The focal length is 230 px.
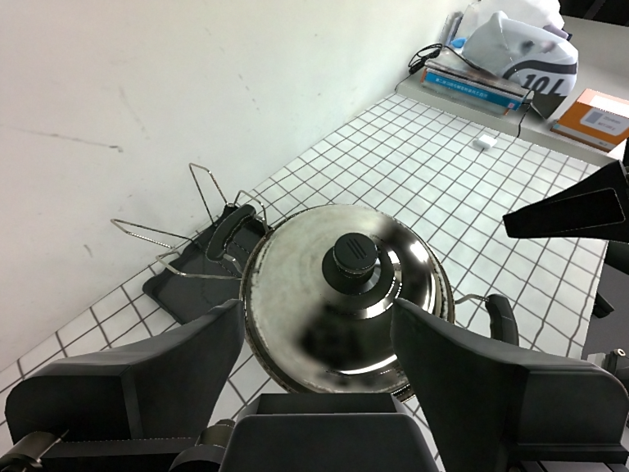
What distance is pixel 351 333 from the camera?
0.626 feet

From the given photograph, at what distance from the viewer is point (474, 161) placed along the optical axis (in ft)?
1.827

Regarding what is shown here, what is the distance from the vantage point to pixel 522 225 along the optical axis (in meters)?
0.197

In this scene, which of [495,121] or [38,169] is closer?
[38,169]

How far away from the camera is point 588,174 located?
0.534 m

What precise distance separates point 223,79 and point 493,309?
0.430m

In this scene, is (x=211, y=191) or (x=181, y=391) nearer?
(x=181, y=391)

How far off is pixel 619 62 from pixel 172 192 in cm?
156.6

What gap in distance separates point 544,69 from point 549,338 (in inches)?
25.22

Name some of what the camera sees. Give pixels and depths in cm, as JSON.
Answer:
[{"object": "blue book", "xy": [461, 86], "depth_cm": 67.1}, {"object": "black bundled cable", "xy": [418, 64], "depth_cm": 74.2}, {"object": "orange cardboard box", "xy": [598, 119], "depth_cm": 55.4}, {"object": "black rack", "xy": [205, 286], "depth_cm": 38.0}, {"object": "thin book", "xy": [485, 88], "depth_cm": 64.3}, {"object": "cooking pot", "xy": [219, 240], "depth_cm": 25.2}]

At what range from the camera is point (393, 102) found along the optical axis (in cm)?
70.8

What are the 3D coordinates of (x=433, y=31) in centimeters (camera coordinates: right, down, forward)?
(39.7, -68.0, 77.5)

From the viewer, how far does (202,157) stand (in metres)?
0.374

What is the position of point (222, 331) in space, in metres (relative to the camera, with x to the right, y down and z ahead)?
(-0.036, 0.038, 0.092)

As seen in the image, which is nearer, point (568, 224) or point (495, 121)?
point (568, 224)

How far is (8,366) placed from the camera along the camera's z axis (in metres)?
0.318

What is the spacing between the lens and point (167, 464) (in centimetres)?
4.0

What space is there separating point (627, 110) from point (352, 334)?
2.826 feet
